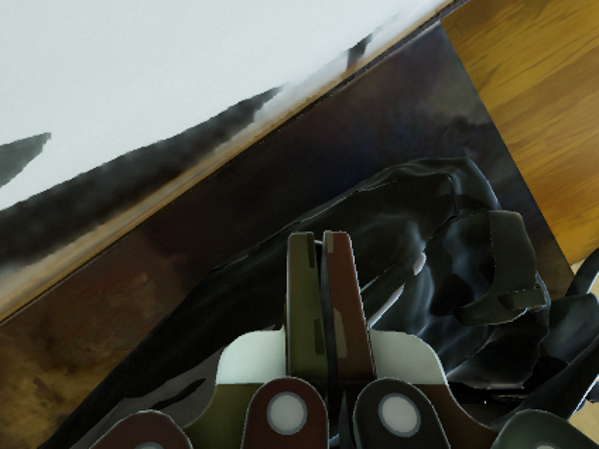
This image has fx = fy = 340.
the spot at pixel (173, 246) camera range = 0.393 m
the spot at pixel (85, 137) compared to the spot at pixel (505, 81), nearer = The spot at pixel (85, 137)
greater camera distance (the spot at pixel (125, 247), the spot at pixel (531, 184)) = The spot at pixel (531, 184)
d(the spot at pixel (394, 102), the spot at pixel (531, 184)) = 0.968 m
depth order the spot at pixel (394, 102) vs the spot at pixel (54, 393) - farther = The spot at pixel (54, 393)
